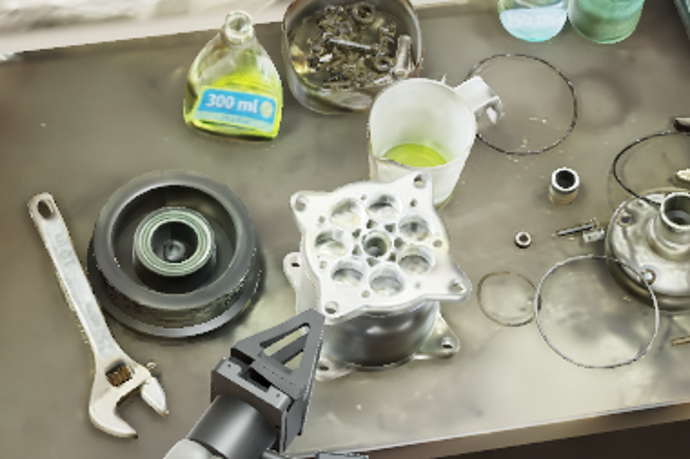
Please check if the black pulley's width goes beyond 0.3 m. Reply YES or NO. NO
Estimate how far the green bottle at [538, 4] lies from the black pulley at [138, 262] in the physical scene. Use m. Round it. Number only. 0.4
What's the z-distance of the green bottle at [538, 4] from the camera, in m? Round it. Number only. 2.6
